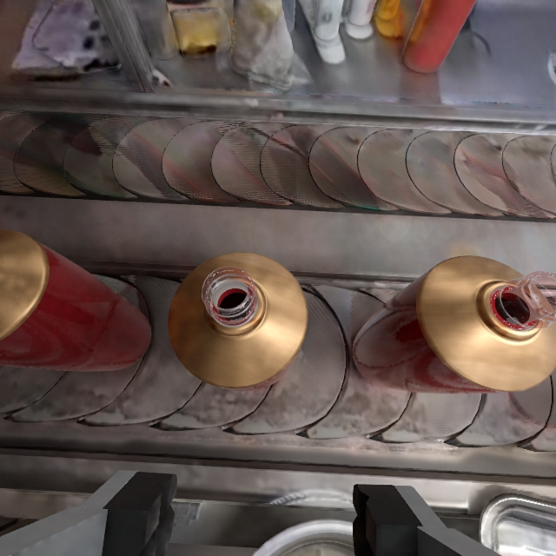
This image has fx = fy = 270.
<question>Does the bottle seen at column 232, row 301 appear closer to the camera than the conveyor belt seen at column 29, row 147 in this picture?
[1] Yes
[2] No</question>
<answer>1</answer>
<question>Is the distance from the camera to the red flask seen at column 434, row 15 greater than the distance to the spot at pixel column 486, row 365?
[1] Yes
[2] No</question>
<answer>1</answer>
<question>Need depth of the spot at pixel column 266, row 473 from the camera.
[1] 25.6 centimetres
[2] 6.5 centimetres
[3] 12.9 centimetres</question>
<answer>1</answer>
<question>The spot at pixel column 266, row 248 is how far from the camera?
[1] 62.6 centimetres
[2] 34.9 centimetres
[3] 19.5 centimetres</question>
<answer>2</answer>
